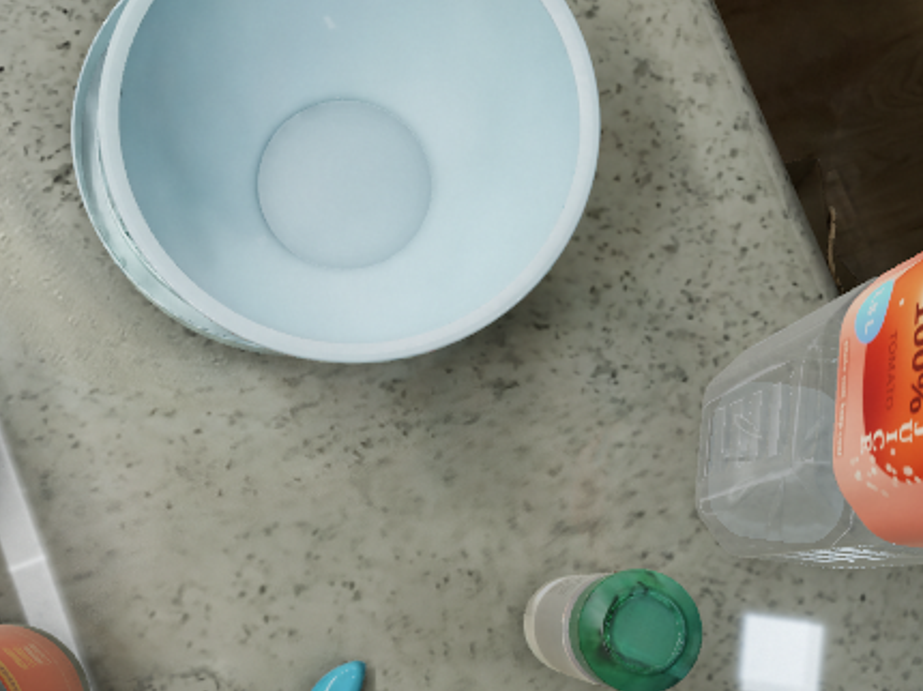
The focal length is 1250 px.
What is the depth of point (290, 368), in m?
0.527
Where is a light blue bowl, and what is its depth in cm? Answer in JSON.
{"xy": [400, 168], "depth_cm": 53.3}
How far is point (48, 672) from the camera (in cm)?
43.8
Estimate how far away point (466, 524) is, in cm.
52.3
